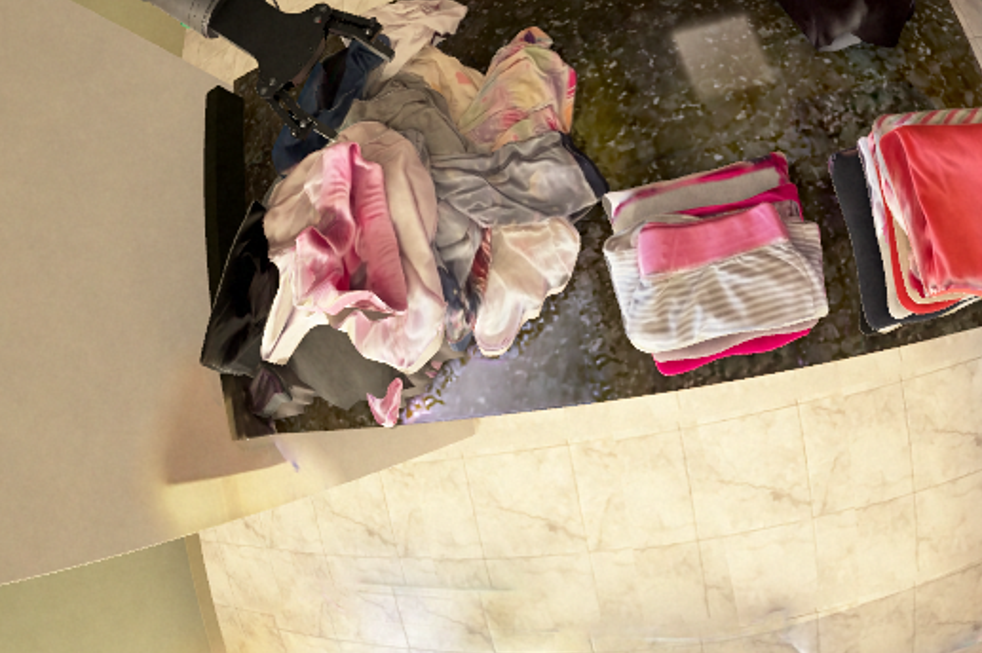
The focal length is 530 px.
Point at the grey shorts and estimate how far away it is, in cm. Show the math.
Pixel: (559, 190)
Opposite edges: (511, 140), (528, 222)
Apparent size = sqrt((528 - 511)**2 + (222 - 140)**2) = 84 px
Real size ~ 10.3 cm
Distance from the camera = focal length * real size / apparent size = 530 * 10.3 / 84 = 65.0 cm
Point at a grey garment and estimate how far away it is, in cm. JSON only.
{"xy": [456, 245], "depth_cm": 58.6}
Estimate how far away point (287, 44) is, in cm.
34.4
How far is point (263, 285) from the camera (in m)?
0.580
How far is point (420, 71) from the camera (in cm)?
68.8
